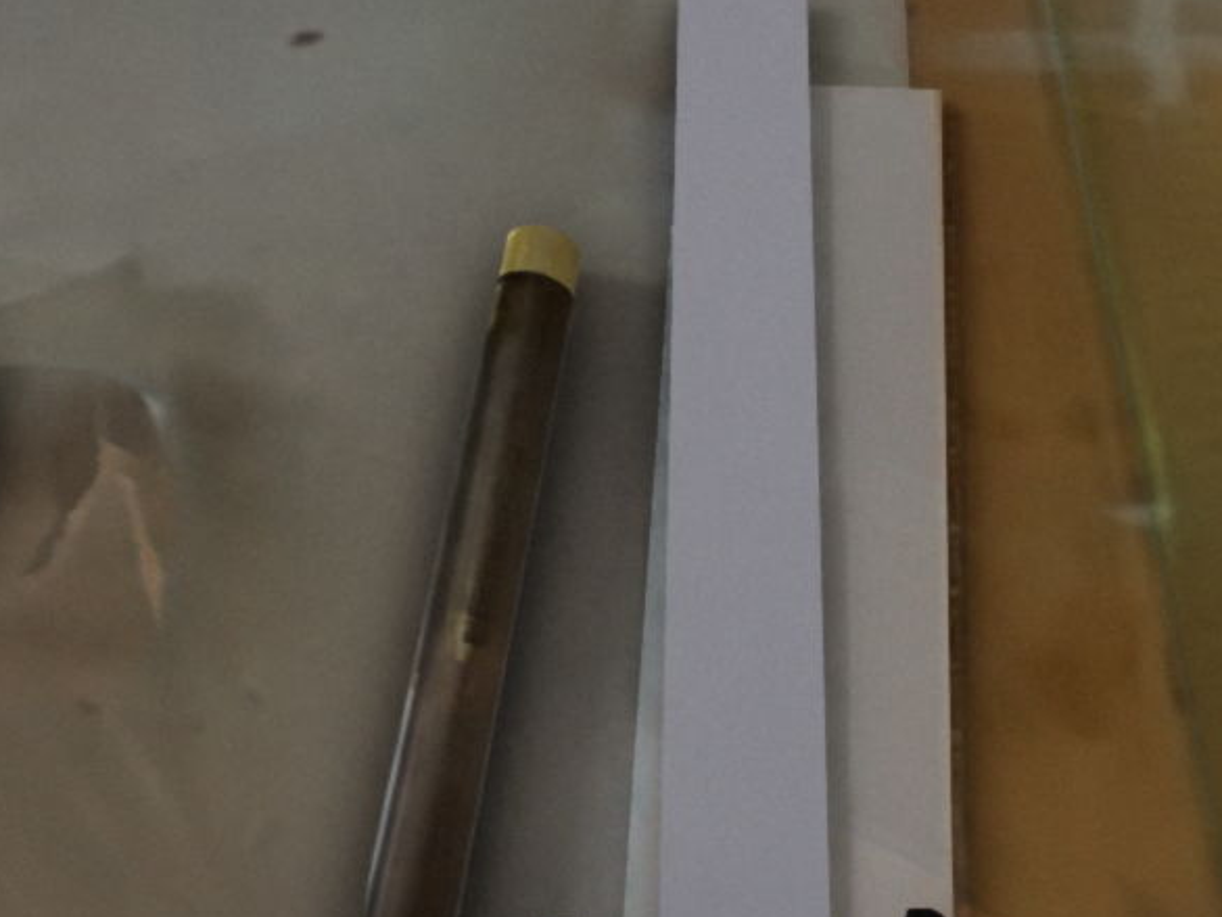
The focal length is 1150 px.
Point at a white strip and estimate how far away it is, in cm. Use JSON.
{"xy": [734, 479], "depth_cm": 18.0}
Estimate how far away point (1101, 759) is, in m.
0.17
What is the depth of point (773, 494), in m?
0.18
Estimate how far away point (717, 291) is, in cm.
19.1
